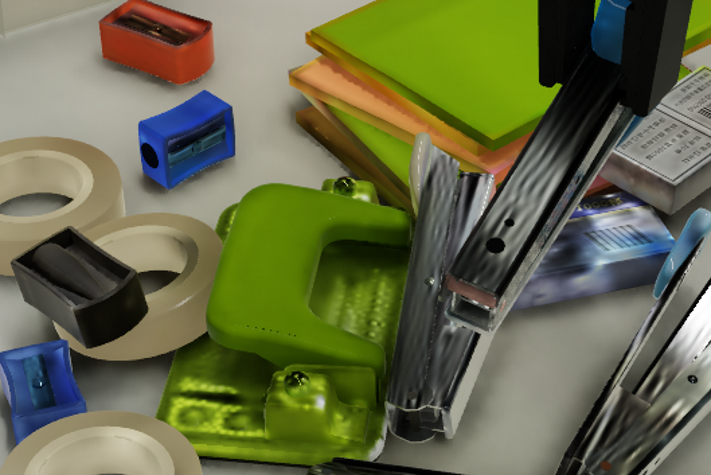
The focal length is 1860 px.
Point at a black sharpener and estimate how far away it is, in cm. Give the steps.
Pixel: (58, 284)
Edge pixels: (53, 320), (106, 251)
Apparent size = sqrt((106 - 53)^2 + (320 - 251)^2) = 87 px
Real size ≈ 2.2 cm
Distance from the camera = focal length * real size / apparent size = 1860 * 2.2 / 87 = 47.0 cm
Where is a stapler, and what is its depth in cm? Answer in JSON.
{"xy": [519, 213], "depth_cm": 39.4}
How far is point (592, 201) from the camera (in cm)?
50.3
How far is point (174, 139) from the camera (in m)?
0.523
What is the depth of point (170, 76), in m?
0.569
